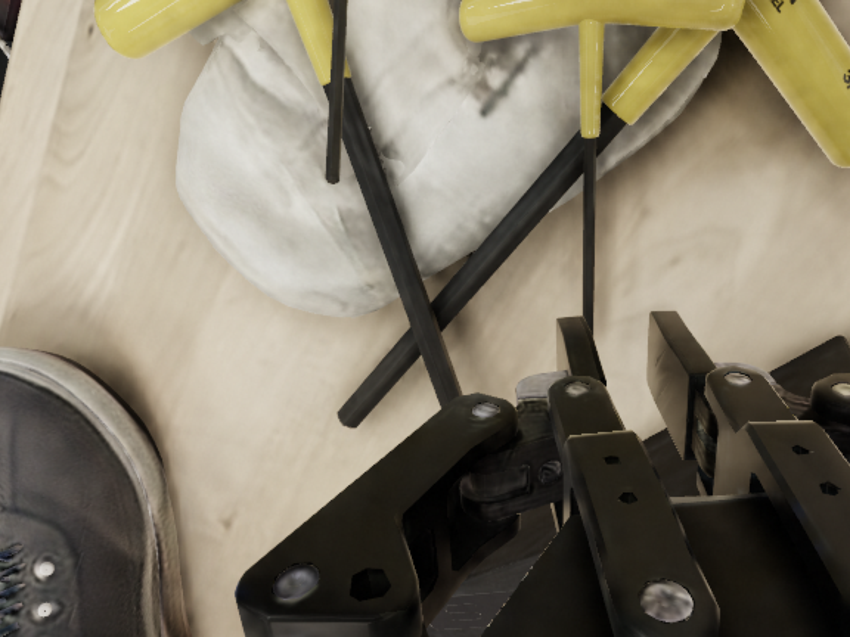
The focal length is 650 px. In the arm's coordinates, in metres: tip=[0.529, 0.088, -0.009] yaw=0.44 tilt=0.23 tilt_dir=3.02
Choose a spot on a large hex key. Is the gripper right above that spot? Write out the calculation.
Large hex key: pixel (371, 183)
Going straight down, the gripper lands at: (615, 290)
Error right in the picture ≈ -0.077 m
Error up in the picture ≈ 0.043 m
Picture right, in the arm's axes = (cos(yaw), sin(yaw)) = (cos(0.44), sin(0.44)) = (0.905, 0.426)
Picture up, in the arm's axes = (-sin(yaw), cos(yaw)) = (-0.426, 0.905)
Move = error right × picture right + error up × picture up = -0.077 × (0.905, 0.426) + 0.043 × (-0.426, 0.905) = (-0.088, 0.006) m
New position = tip + move = (0.529, 0.088) + (-0.088, 0.006) = (0.441, 0.094) m
Length of the move = √((-0.088)² + 0.006²) = 0.088 m
Lined up (within 0.02 m)? 0.088 ≥ 0.02, so no
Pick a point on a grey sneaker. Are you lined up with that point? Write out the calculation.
Grey sneaker: pixel (36, 423)
Going straight down, the gripper lands at: (615, 290)
Error right in the picture ≈ -0.215 m
Error up in the picture ≈ -0.041 m
Picture right, in the arm's axes = (cos(yaw), sin(yaw)) = (cos(0.44), sin(0.44)) = (0.905, 0.426)
Picture up, in the arm's axes = (-sin(yaw), cos(yaw)) = (-0.426, 0.905)
Move = error right × picture right + error up × picture up = -0.215 × (0.905, 0.426) + (-0.041) × (-0.426, 0.905) = (-0.177, -0.129) m
New position = tip + move = (0.529, 0.088) + (-0.177, -0.129) = (0.352, -0.041) m
Length of the move = √((-0.177)² + (-0.129)²) = 0.219 m
Lined up (within 0.02 m)? 0.219 ≥ 0.02, so no
